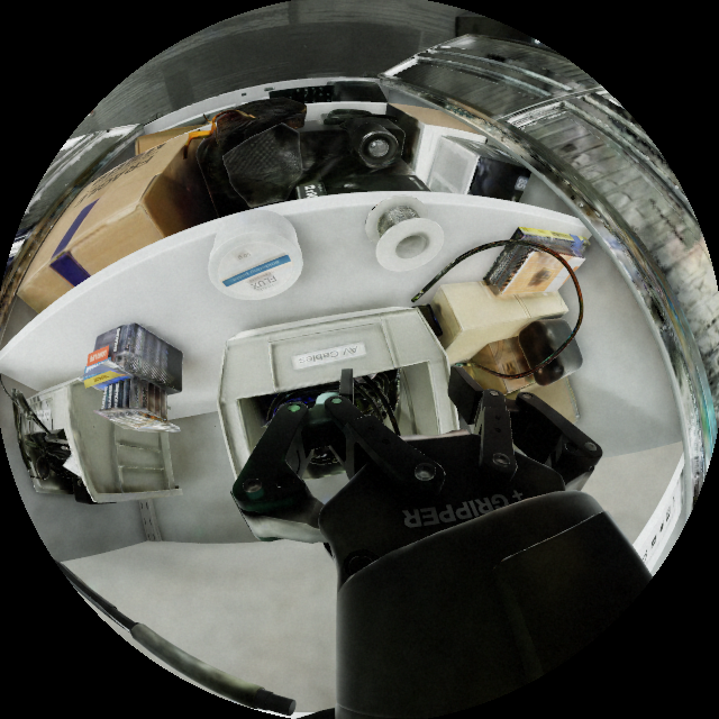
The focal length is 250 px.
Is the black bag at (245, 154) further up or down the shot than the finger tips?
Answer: up
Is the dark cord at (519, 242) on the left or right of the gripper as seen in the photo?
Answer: right
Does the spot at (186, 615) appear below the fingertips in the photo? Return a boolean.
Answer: true
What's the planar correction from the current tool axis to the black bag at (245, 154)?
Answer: left: 16.8 cm / up: 23.4 cm
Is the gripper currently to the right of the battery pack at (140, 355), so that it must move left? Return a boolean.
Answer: true
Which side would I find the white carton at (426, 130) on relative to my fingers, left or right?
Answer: right
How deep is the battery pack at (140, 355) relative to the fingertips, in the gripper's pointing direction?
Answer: approximately 2.3 cm
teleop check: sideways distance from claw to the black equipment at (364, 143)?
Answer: left: 1.3 cm
